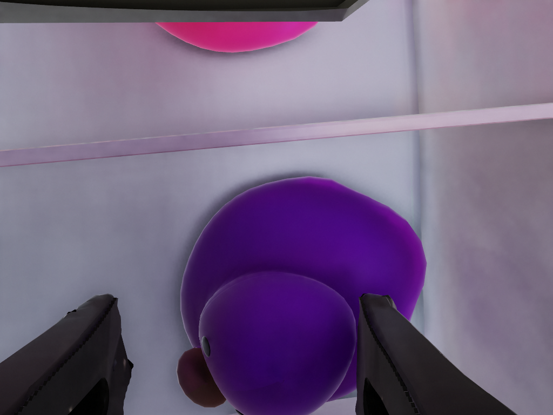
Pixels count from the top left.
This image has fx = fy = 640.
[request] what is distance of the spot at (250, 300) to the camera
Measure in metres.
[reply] ~0.108 m
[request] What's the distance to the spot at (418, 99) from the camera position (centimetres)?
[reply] ~15.0 cm
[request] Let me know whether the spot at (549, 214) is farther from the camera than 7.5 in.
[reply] no
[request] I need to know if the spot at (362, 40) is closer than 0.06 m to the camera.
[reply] no
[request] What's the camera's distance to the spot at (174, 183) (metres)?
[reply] ~0.146 m
